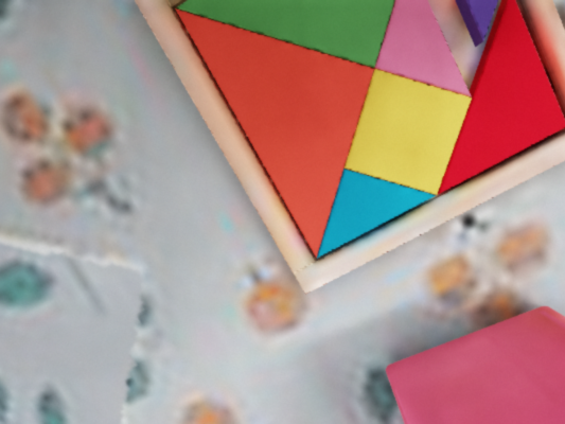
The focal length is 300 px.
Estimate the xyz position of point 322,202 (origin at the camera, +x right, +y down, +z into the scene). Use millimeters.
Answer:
(15, -3, 107)

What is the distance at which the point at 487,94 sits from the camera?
97mm

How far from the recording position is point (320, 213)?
10.7cm

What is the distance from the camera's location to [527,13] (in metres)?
0.092

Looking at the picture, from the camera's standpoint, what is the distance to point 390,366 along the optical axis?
0.121m

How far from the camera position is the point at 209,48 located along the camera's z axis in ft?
0.335

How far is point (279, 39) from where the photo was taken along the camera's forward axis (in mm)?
101

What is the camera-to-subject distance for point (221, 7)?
100 mm

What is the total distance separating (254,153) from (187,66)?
0.118 ft

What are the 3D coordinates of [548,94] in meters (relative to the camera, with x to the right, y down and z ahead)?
(0.089, -0.039, 0.095)

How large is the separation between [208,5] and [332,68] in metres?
0.045

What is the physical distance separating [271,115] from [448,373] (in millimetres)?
111

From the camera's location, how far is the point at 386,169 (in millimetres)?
103

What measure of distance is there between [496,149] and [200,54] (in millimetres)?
108

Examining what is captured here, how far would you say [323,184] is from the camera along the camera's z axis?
0.347ft

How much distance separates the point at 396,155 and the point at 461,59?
0.130ft

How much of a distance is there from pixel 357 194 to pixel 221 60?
0.065 meters

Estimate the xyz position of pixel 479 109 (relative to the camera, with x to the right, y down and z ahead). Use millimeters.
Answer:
(67, -34, 98)
